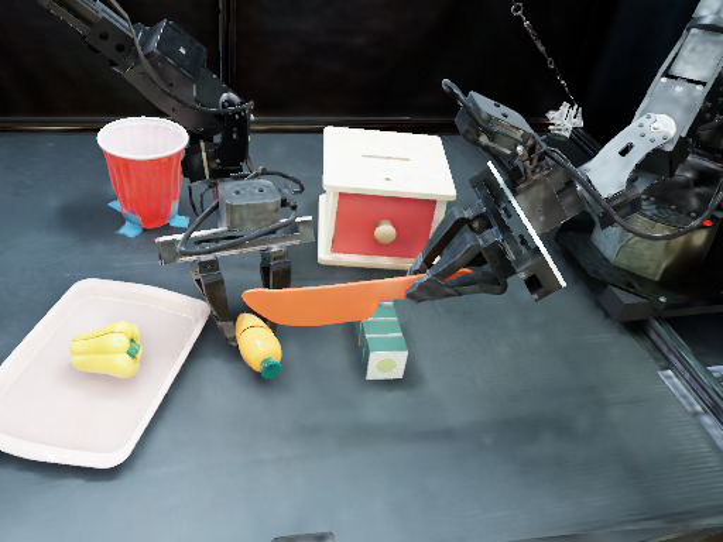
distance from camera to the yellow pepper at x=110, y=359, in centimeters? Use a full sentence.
From where the picture was taken, the yellow pepper at x=110, y=359 is about 58 centimetres away.
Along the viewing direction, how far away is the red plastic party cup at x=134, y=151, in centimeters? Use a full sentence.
The red plastic party cup at x=134, y=151 is at a depth of 82 centimetres.
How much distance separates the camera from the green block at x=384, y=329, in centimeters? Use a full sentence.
Along the camera's viewing axis, the green block at x=384, y=329 is 65 centimetres out.
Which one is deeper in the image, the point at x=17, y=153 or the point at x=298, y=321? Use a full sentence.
Given the point at x=298, y=321 and the point at x=17, y=153, the farther one from the lens is the point at x=17, y=153.
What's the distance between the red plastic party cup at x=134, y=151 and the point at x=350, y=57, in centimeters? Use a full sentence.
As the crow flies, the red plastic party cup at x=134, y=151 to the point at x=350, y=57 is 39 centimetres.
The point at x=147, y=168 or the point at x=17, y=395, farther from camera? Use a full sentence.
Measured from the camera, the farther of the point at x=147, y=168 and the point at x=17, y=395 is the point at x=147, y=168.
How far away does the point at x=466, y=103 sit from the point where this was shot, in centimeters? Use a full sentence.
The photo places the point at x=466, y=103 at a depth of 46 centimetres.
